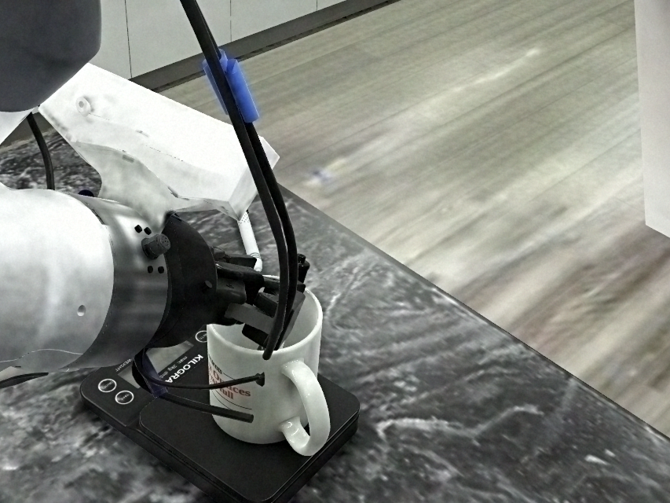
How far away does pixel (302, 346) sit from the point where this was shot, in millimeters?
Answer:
Roughly 632 mm.
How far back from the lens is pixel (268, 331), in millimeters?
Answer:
Roughly 535 mm.
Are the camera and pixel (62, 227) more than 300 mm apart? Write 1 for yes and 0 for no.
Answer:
1
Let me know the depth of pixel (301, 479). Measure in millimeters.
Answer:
Roughly 677 mm.
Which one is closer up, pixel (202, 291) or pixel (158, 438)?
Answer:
Pixel (202, 291).
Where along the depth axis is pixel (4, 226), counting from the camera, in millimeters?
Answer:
Roughly 374 mm.
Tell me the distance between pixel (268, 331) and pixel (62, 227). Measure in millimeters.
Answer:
Roughly 158 mm.
